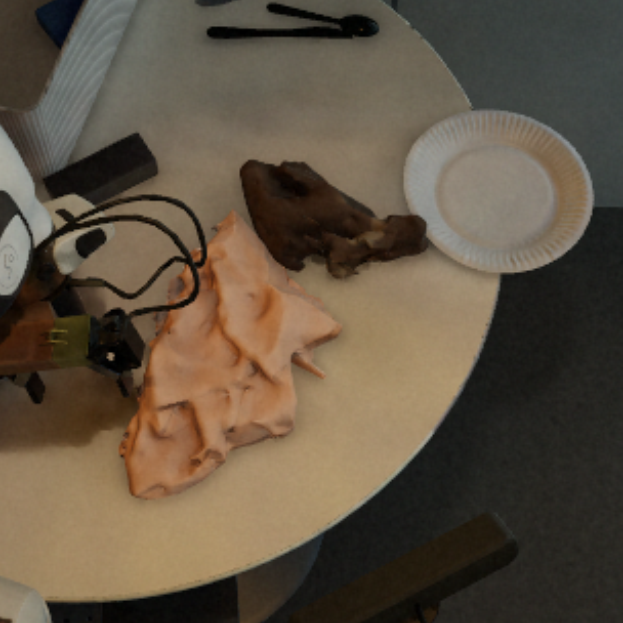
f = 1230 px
How far is the spot at pixel (384, 257) from the black spoon at (353, 27)? Give it in m. Answer in JSON.
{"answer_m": 0.35}

How far is the black plastic knife at (312, 31) from me, looking through this camera? Give it in m. Answer in JSON.
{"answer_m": 1.58}

Straight-line distance, the white paper plate at (482, 185) to the dark gray block at (109, 177)? Give it in m. Answer in JSON.
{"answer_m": 0.44}

What distance is there between the peach orange clothing at (228, 404) and the black plastic knife at (312, 31)? Give it in m. Answer in JSON.
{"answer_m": 0.55}

Which is the more distant of the spot at pixel (68, 1) and the peach orange clothing at (228, 404)? Answer in JSON.
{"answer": "spot at pixel (68, 1)"}

